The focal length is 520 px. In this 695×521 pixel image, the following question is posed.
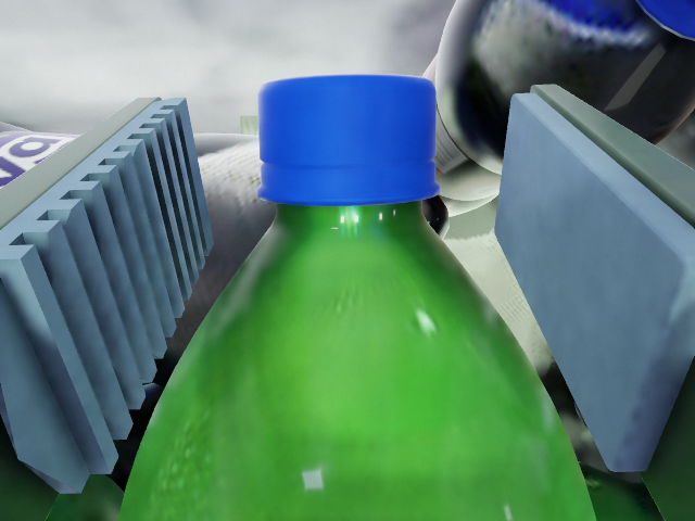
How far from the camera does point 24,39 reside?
166 millimetres

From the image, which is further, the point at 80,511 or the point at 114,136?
the point at 80,511

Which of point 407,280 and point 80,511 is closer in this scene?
point 407,280

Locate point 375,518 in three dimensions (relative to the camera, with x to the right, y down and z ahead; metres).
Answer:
(0.004, 0.033, 0.066)

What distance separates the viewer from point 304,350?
7.4 centimetres

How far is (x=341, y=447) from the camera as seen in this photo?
0.069m

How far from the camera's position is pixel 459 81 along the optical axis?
0.391 feet

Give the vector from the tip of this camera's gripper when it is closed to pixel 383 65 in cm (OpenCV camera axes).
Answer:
(1.4, -5.9, 11.6)

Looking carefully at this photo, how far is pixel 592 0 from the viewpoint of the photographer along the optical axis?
3.54 inches

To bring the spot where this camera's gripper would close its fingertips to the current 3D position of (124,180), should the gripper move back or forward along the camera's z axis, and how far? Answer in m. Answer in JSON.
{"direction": "back", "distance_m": 0.025}

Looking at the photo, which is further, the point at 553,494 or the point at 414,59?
the point at 414,59

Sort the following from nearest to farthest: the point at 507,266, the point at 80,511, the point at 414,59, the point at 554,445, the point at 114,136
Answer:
the point at 114,136 → the point at 554,445 → the point at 80,511 → the point at 414,59 → the point at 507,266

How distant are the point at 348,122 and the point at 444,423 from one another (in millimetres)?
44

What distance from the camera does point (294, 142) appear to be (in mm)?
77

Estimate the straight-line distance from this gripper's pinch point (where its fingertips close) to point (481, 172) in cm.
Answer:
8.3

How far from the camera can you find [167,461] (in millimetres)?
79

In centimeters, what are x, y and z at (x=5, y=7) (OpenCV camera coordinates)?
(-9.5, -7.0, 14.5)

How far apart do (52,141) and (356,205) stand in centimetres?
17.2

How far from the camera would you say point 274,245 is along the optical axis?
85 millimetres

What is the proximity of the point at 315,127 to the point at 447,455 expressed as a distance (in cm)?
4.9

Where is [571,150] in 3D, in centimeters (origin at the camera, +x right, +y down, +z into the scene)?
(2.3, -1.1, 5.4)

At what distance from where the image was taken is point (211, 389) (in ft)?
0.257

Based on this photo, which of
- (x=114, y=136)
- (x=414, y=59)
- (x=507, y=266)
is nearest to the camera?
(x=114, y=136)

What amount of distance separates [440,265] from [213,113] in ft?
0.647

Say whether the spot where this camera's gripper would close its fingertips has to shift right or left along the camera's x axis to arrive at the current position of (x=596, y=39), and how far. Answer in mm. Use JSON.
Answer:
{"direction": "right", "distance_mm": 44}

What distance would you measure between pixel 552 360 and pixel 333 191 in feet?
0.753

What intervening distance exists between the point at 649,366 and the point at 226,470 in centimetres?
5.5
